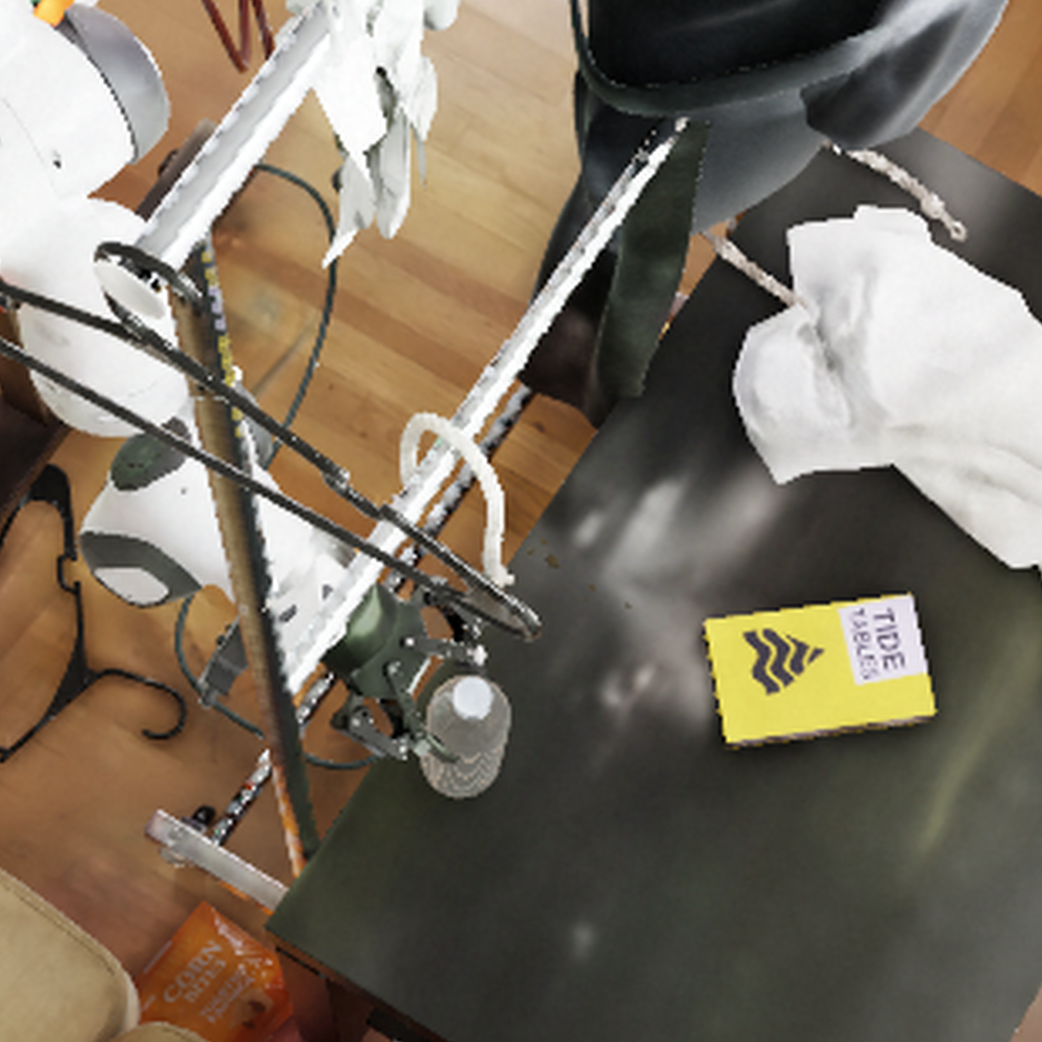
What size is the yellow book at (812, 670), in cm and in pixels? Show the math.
True span ≈ 17.7 cm
Endpoints: (713, 684), (923, 656)
Span in the image = √((923 - 713)² + (684 - 656)²) = 212 px
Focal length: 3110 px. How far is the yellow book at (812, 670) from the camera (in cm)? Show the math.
Distance from the camera = focal length · true span / span in the image = 3110 · 17.7 / 212 = 259.7 cm
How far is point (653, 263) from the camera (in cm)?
243.9
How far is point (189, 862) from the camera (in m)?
2.838
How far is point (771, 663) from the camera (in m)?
2.558
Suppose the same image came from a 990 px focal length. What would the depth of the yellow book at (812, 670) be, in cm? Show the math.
Distance from the camera = focal length · true span / span in the image = 990 · 17.7 / 212 = 82.7 cm
